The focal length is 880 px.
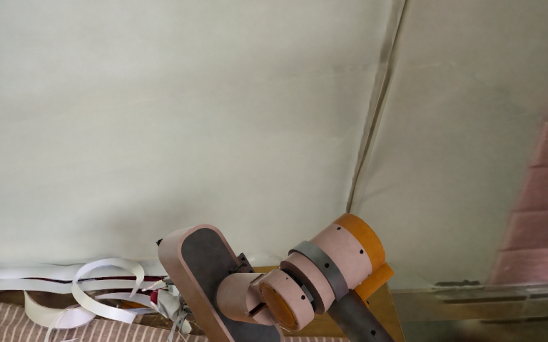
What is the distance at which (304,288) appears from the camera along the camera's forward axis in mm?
685

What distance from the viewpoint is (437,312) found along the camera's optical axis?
1.246 meters

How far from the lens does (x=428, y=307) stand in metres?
1.234

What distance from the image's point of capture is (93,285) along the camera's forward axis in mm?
1043

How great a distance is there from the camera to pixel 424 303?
1225 mm

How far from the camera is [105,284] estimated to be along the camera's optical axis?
3.426 feet

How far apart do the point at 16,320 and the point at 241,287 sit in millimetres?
393

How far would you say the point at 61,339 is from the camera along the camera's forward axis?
100.2 centimetres

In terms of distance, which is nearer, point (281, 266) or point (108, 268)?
point (281, 266)

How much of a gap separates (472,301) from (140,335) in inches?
19.12

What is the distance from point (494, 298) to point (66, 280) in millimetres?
590

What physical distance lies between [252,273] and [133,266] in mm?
351

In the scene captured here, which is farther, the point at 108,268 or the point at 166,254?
the point at 108,268

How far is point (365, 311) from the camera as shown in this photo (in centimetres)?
70.1

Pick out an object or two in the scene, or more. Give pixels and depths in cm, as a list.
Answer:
- cream tape roll [38,311]: 100.4 cm
- curved white strip [146,303]: 104.5 cm
- slotted white paper [8,281]: 103.6 cm
- crumpled white scrap [175,308]: 94.4 cm

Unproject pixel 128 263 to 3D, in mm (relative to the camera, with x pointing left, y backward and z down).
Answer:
(178, -1074, 113)

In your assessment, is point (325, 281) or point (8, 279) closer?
point (325, 281)

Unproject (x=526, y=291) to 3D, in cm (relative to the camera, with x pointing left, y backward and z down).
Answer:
(-35.4, -123.4, 16.8)
